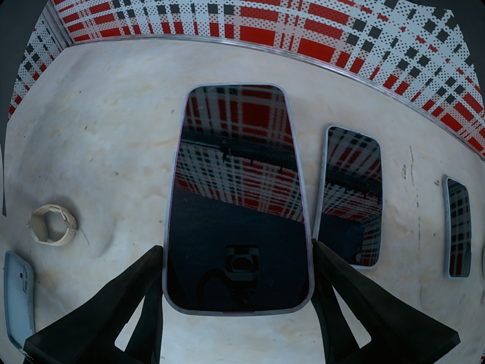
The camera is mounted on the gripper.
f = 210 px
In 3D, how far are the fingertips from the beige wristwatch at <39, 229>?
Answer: 23.3 centimetres
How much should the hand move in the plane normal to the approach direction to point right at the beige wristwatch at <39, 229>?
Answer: 22.6 centimetres to the left and 3.7 centimetres down
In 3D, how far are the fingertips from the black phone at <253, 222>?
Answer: 2.1 centimetres
